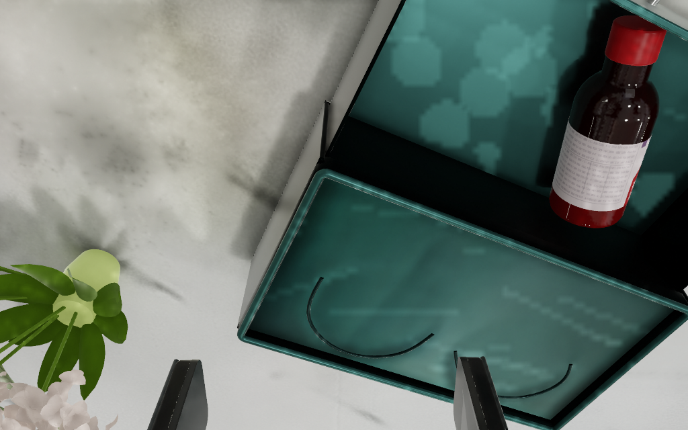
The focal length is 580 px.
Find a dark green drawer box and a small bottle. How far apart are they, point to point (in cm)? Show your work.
Dark green drawer box: at (512, 296), depth ≈ 34.5 cm
Small bottle: at (600, 194), depth ≈ 32.6 cm
Offset in the image plane ≈ 7.5 cm
Depth offset = 34.5 - 32.6 = 1.9 cm
Straight-line distance = √(offset in the image plane² + depth offset²) = √(7.5² + 1.9²) = 7.7 cm
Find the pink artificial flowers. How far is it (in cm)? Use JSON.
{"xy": [64, 314], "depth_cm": 38.9}
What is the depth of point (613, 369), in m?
0.380
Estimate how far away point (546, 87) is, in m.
0.334
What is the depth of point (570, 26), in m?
0.313
